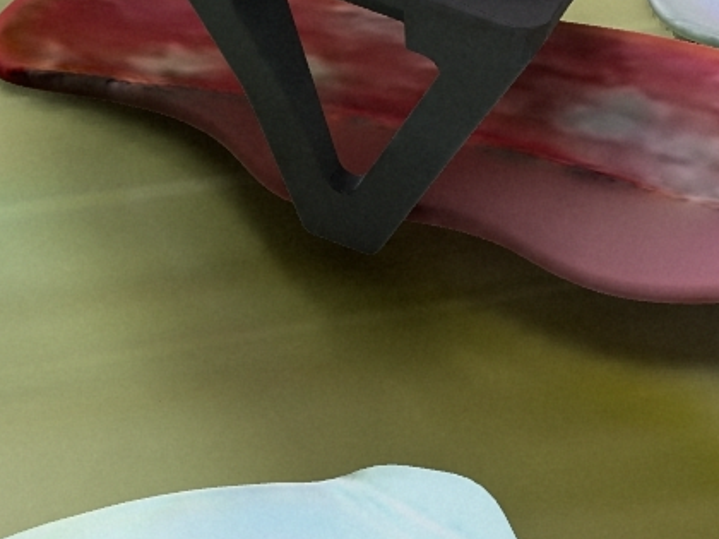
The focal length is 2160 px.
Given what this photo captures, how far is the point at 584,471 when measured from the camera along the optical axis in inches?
14.04

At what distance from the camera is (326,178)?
376 millimetres

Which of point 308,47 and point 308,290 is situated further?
point 308,47

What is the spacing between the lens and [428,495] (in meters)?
0.34

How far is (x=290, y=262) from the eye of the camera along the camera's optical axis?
39.7 cm

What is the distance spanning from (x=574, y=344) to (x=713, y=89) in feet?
0.20

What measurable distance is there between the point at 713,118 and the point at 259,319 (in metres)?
0.09

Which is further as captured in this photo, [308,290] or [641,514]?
[308,290]

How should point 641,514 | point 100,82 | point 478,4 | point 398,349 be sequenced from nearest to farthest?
point 478,4
point 641,514
point 398,349
point 100,82

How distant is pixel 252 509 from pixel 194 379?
37mm

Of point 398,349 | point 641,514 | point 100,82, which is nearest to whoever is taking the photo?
point 641,514

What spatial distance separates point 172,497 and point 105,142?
105 mm

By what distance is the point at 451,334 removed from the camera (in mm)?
383

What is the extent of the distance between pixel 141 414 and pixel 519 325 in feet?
0.23

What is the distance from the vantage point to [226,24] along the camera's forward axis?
351 mm

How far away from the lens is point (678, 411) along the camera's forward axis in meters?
0.37

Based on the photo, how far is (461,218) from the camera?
37.8 centimetres

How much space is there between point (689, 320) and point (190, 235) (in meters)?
0.09

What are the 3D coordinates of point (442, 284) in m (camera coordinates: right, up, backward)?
(0.015, -0.003, -0.394)

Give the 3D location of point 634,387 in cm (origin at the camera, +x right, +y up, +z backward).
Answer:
(4.8, -2.0, -37.4)

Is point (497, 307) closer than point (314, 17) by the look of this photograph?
Yes

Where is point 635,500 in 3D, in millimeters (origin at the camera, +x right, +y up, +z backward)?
(45, -38, -352)

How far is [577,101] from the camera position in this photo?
405mm
